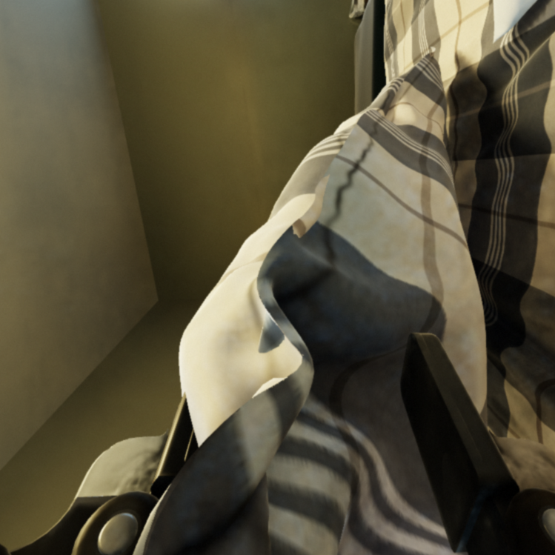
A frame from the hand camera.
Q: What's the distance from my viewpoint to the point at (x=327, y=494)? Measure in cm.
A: Roughly 6.9cm.
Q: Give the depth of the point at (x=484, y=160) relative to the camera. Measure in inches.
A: Somewhere near 19.2in.
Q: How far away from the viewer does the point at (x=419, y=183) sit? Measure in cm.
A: Roughly 21.5cm from the viewpoint.
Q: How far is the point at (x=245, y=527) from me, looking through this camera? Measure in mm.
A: Somewhere near 45mm.
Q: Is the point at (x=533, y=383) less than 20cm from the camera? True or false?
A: False
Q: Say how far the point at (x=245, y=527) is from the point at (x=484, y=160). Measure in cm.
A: Just about 58.0cm.
